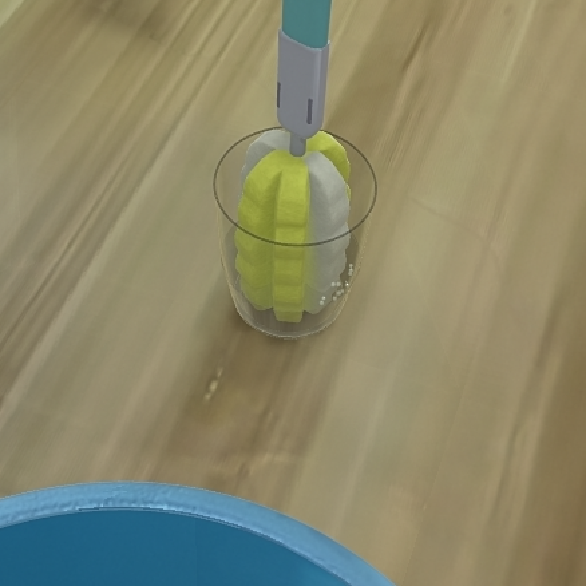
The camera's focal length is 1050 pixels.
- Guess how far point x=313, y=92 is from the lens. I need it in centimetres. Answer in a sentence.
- The distance from the camera to point x=313, y=92 is 41.9 centimetres.
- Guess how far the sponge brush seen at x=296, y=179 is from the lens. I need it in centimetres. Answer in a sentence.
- The distance from the camera to the sponge brush seen at x=296, y=179 is 44.8 centimetres.
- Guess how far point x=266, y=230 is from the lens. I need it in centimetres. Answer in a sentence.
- The distance from the camera to point x=266, y=230 is 47.2 centimetres.
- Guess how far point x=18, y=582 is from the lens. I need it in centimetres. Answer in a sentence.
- The distance from the camera to point x=18, y=582 is 29.5 centimetres.
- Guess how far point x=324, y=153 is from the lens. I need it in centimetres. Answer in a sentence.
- The distance from the camera to point x=324, y=153 is 46.1 centimetres.
